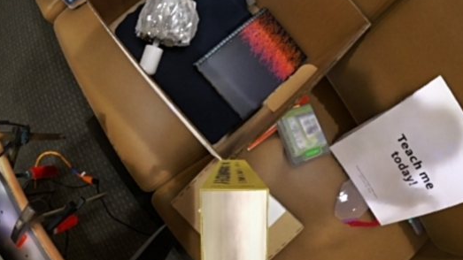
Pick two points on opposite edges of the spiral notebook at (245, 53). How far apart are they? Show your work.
True span ≈ 15.5 cm
Edges: (228, 34), (276, 88)
Apparent span = √((276 - 228)² + (88 - 34)²) = 72 px
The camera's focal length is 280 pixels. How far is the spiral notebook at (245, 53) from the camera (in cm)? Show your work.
Distance = focal length × true span / apparent span = 280 × 15.5 / 72 = 60.3 cm
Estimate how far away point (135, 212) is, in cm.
102.7
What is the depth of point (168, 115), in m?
0.596
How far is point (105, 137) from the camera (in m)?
0.969
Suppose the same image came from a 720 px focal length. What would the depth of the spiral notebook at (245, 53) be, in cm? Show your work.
Distance = focal length × true span / apparent span = 720 × 15.5 / 72 = 155.0 cm
